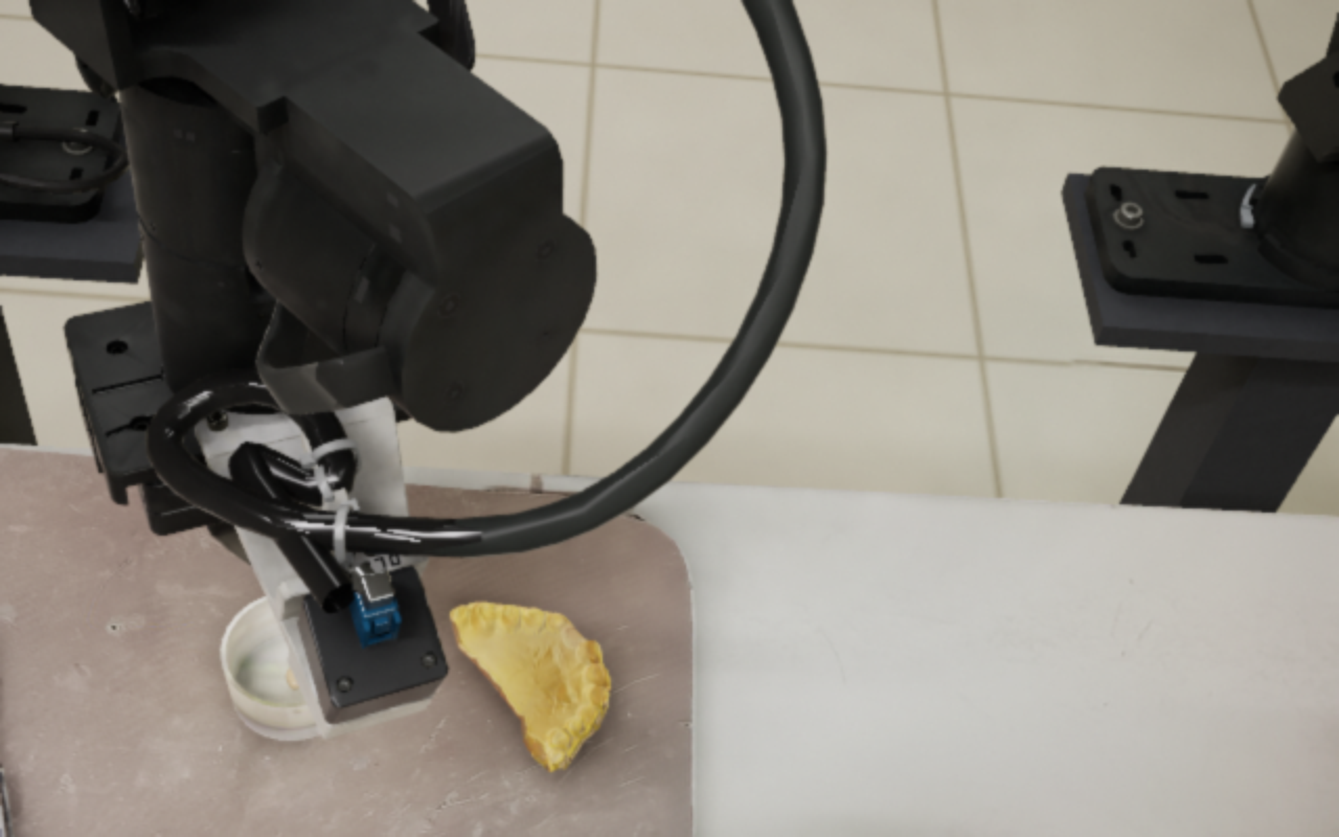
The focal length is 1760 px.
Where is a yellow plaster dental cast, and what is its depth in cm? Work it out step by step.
Pixel: (555, 666)
Opposite edges: (501, 605), (589, 735)
Size in the image = √((589 - 501)² + (735 - 605)²) = 157 px
True size ≈ 5.4 cm
Distance = focal length × true size / size in the image = 1760 × 5.4 / 157 = 60.5 cm
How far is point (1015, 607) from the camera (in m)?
0.652
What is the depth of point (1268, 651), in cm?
65.2
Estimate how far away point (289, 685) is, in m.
0.590
